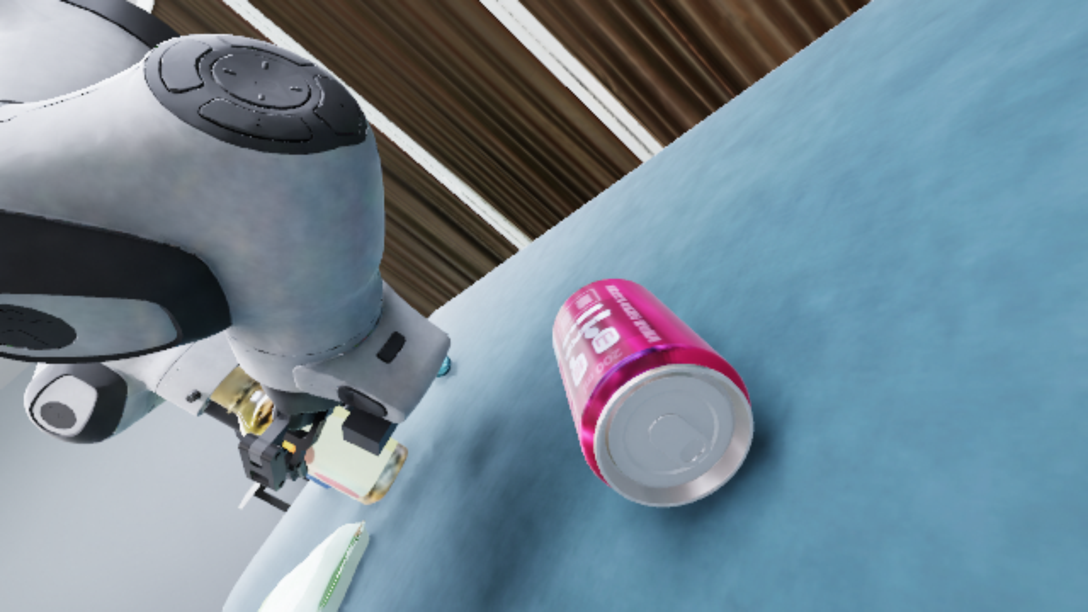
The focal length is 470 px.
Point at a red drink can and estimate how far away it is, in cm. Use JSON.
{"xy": [621, 402], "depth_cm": 13.4}
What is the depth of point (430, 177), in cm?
130.4
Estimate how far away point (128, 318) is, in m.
0.181
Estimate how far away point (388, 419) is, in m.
0.284
